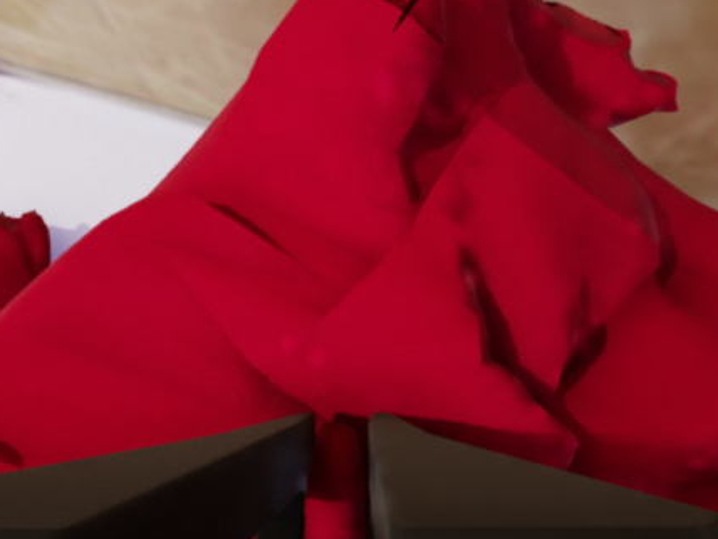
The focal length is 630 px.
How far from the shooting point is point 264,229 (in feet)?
0.410

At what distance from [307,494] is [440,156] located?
0.068m

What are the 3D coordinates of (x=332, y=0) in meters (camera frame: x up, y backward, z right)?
(0.053, -0.124, -0.005)

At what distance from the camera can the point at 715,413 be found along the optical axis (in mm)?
97

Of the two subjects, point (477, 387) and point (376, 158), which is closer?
point (477, 387)

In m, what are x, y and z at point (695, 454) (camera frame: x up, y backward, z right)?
(-0.028, -0.094, 0.052)

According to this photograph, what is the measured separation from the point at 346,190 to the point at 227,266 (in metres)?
0.026

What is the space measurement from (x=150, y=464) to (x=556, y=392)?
71mm

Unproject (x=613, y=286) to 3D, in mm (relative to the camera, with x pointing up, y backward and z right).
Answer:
(-3, -113, 47)

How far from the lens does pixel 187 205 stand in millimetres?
122

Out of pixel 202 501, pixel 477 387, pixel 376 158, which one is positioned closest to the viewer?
pixel 202 501

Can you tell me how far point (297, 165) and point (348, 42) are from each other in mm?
25

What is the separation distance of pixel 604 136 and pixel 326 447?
0.344 feet

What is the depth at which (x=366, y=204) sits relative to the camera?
116 mm

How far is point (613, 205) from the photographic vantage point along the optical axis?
118 millimetres

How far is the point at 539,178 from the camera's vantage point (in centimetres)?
11.7

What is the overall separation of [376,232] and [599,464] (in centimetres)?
5.4

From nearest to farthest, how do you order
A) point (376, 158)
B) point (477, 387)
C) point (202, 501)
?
point (202, 501)
point (477, 387)
point (376, 158)

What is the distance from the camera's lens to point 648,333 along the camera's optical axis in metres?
0.112

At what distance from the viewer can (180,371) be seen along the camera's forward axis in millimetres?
117

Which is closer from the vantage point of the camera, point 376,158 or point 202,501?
point 202,501

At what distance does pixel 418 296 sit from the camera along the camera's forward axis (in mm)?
101
